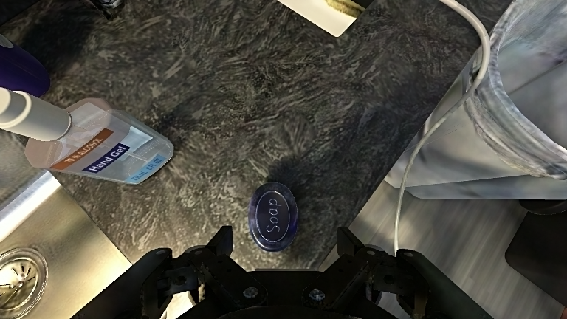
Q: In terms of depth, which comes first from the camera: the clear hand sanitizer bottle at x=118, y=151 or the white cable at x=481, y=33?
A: The clear hand sanitizer bottle
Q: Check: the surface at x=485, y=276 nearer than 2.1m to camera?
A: Yes
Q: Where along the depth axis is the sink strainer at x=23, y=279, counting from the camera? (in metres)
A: Roughly 0.366m
